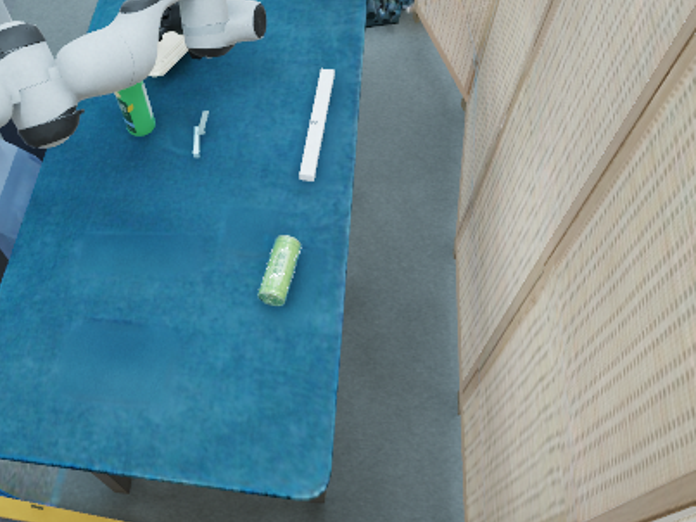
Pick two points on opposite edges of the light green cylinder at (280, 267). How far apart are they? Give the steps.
True size ≈ 14.0 cm
Opposite edges: (269, 304), (290, 236)
Size in the image = √((290 − 269)² + (304 − 236)²) = 71 px
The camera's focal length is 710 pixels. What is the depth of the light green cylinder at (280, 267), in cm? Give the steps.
Depth = focal length × true size ÷ size in the image = 710 × 14.0 ÷ 71 = 140.0 cm
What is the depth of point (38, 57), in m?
1.209
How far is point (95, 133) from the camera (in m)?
1.651
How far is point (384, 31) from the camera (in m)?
2.710
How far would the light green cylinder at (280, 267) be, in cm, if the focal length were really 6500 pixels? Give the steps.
Depth = focal length × true size ÷ size in the image = 6500 × 14.0 ÷ 71 = 1281.7 cm
